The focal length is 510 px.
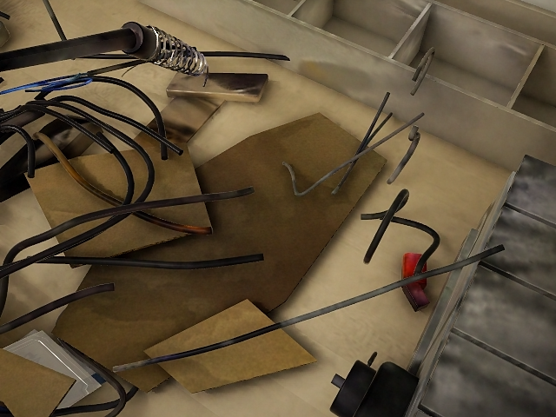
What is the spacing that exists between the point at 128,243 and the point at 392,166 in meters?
0.27

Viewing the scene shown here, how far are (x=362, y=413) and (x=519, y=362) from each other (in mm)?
102

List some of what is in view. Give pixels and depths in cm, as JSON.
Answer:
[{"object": "small flat block", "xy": [205, 95], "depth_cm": 55.4}]

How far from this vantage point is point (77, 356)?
1.348 feet

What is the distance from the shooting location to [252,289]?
0.44 meters

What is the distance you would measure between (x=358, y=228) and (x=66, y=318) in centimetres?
27.0

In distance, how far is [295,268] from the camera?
44.7cm

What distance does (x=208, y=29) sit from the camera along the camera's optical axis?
61.1 centimetres

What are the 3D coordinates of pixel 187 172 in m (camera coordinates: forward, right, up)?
(0.489, -0.088, 0.035)

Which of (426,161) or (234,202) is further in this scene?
(426,161)

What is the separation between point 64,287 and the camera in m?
0.45

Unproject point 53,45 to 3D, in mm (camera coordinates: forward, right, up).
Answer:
(351, -156, 113)

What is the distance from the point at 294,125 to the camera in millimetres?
529

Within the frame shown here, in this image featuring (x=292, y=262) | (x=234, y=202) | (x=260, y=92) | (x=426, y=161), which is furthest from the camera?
(x=260, y=92)

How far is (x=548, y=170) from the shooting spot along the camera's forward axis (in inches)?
14.57

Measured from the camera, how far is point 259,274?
444 mm

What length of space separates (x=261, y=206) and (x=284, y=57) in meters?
0.19

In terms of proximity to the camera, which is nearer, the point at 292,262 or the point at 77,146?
the point at 292,262
